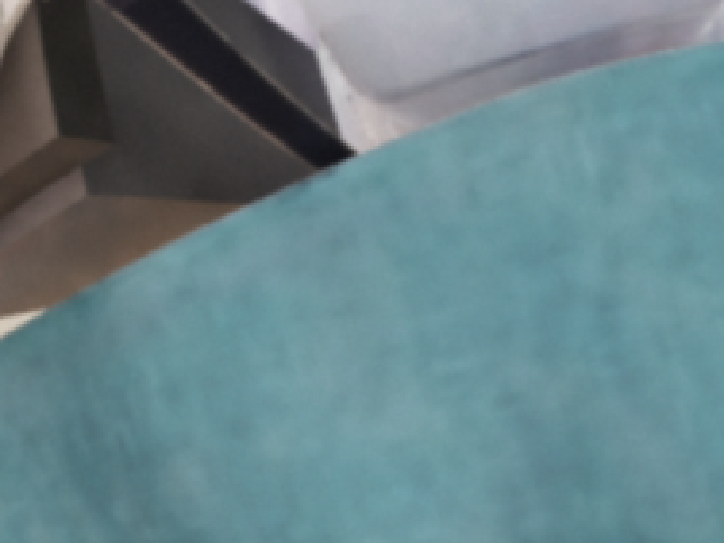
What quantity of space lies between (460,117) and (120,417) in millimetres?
136

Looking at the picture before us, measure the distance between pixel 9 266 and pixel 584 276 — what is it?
20.9 centimetres

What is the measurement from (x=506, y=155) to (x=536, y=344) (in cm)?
4.9

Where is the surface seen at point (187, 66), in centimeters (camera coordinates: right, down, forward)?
(-4.5, -5.0, 16.3)

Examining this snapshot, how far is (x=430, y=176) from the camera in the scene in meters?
0.178

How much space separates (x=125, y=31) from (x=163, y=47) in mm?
124

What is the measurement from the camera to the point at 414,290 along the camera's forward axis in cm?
18.0

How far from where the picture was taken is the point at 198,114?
304mm

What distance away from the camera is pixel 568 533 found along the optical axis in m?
0.171

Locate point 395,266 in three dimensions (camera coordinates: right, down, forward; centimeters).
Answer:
(0.9, -0.1, 18.1)

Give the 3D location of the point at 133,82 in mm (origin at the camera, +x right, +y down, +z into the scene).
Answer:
(-92, -74, 257)

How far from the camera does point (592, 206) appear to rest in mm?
166

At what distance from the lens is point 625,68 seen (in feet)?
0.536

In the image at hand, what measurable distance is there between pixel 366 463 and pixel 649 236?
0.322 ft

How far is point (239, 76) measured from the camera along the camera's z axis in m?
0.174

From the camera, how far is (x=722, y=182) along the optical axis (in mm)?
157

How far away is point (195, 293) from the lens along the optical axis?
198 millimetres
